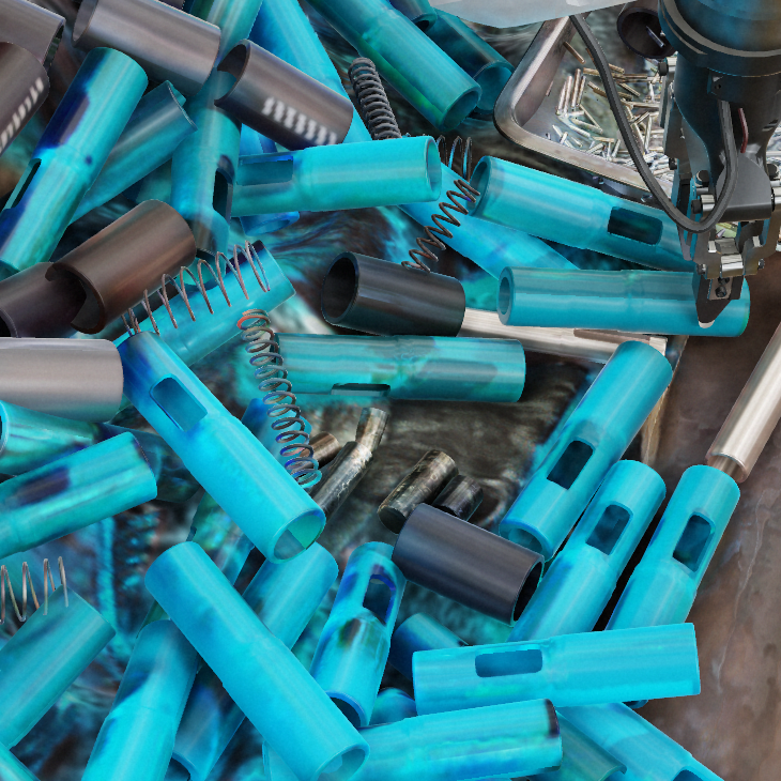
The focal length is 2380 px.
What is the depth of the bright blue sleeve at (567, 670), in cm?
97.4
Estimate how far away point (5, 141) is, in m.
1.019
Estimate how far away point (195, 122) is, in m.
1.074
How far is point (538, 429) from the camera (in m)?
1.098
